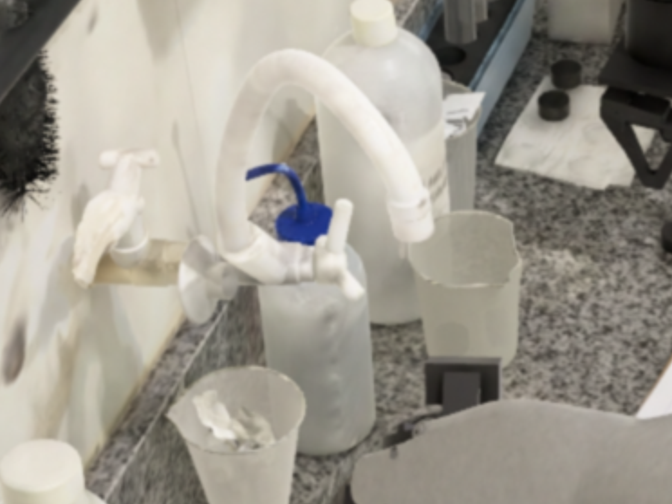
Operator: What's the camera's distance to the white tap spout at <405, 185>?
Robot: The camera is separated from the white tap spout at <405, 185> by 131 cm.
Operator: Estimate the camera's range to the black bottle brush at <15, 116>.
Robot: The scene depth at the black bottle brush at <15, 116> is 141 cm.
Operator: Give me the range from the camera to the white wall tap at <102, 233>.
Robot: Relative to the camera, the white wall tap at <102, 233> sits at a depth of 149 cm.
Operator: what is distance of the white plastic tap handle at <333, 261> to the camera
Robot: Seen from the camera, the white plastic tap handle at <333, 261> lies at a depth of 154 cm.
Operator: Give me the difference in range between the spot at pixel <24, 347> and the spot at pixel <497, 423>, the first being farther.
Robot: Along the optical axis, the spot at pixel <24, 347> is offset behind the spot at pixel <497, 423> by 27 cm.
Operator: So how far is the white tap spout at <405, 185> from the spot at pixel <497, 423>?
Robot: Straight-line distance, the white tap spout at <405, 185> to the spot at pixel <497, 423>: 14 cm.
